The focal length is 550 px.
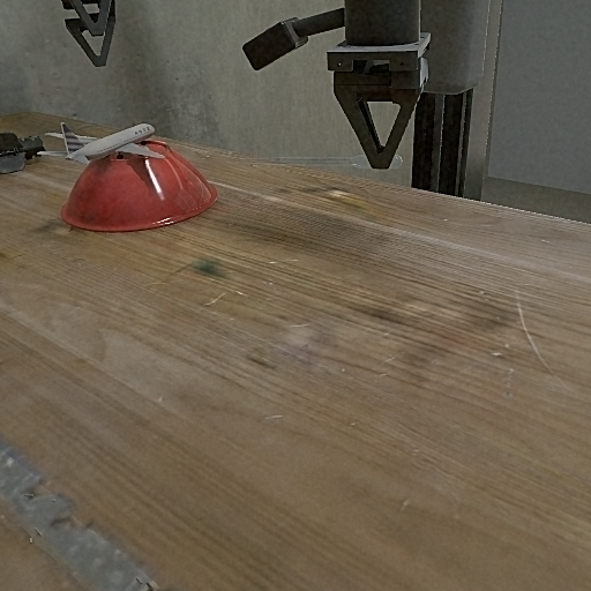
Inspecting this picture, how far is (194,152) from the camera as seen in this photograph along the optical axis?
2.490ft

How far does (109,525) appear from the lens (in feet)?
0.835

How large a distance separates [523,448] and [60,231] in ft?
1.470

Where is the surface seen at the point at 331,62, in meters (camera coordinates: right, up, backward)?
(0.026, 0.166, -0.380)

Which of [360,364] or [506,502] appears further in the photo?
[360,364]

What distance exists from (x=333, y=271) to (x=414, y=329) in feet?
0.321

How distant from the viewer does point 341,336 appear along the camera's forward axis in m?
0.367

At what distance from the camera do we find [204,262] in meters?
0.467

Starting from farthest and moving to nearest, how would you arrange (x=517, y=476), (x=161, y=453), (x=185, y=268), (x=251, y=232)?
(x=251, y=232), (x=185, y=268), (x=161, y=453), (x=517, y=476)

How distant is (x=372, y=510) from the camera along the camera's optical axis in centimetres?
25.4

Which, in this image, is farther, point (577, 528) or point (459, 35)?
point (459, 35)

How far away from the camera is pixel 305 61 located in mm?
1655

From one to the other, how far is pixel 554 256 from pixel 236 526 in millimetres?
337

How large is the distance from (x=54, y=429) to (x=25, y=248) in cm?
25.8

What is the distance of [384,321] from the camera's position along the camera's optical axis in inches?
14.95

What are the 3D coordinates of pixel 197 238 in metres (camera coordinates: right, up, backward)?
(-0.090, 0.054, -0.510)

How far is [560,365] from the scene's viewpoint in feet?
1.088
